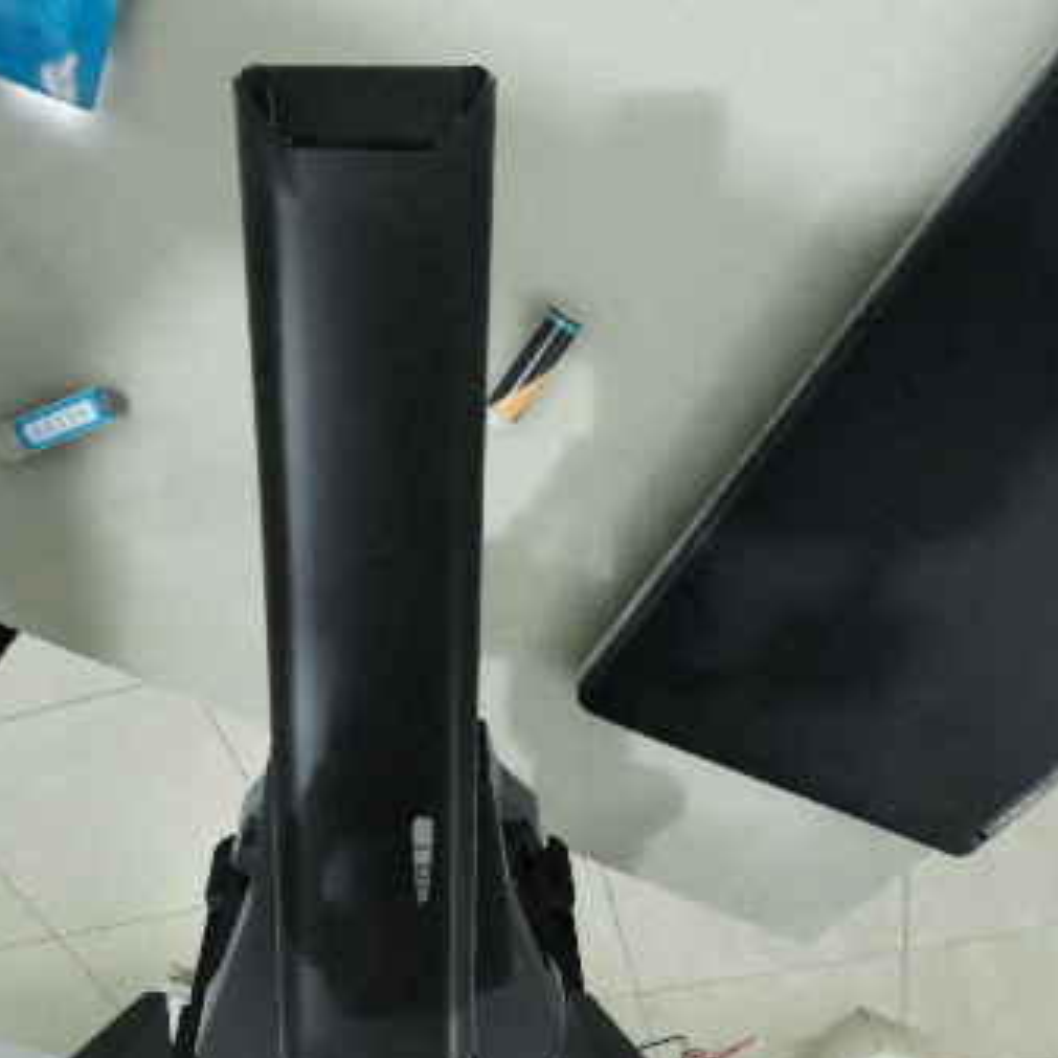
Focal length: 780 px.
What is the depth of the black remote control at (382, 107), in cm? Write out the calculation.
Physical size ≈ 2.7 cm
Edge pixels: (257, 106), (467, 109)
Size in pixels = sqrt((467 - 257)^2 + (109 - 106)^2) = 210 px
Depth = focal length * physical size / size in pixels = 780 * 2.7 / 210 = 10.0 cm
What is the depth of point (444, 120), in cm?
10.0
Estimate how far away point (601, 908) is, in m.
1.762
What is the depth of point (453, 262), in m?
0.104
